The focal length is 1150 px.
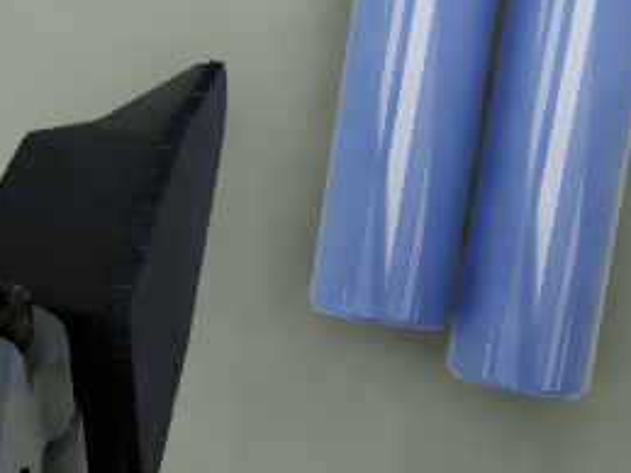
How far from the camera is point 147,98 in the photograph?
0.11 metres

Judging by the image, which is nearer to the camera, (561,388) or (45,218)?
(45,218)

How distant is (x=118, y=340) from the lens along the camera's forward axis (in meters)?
0.08

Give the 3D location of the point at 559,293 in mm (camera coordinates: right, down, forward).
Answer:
(29, 7, 138)

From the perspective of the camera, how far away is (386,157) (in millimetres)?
139

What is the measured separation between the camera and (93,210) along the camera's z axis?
87mm

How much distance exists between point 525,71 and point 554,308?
0.094 ft

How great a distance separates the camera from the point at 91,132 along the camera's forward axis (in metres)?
0.10

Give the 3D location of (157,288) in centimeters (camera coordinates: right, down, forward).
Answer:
(-1.2, 0.4, 8.8)

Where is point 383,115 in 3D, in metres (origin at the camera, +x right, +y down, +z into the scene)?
(0.008, -0.015, 0.139)

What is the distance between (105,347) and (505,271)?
2.83 inches

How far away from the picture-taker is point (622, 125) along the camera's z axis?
0.459 ft

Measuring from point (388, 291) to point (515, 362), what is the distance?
0.057ft

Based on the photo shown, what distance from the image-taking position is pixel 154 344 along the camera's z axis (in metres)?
0.09

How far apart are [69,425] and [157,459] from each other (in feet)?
0.06

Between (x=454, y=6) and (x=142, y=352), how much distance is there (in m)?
0.07

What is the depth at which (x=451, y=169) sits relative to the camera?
5.52 inches

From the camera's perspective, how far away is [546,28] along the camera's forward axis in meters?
0.14

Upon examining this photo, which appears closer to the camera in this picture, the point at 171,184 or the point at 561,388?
the point at 171,184
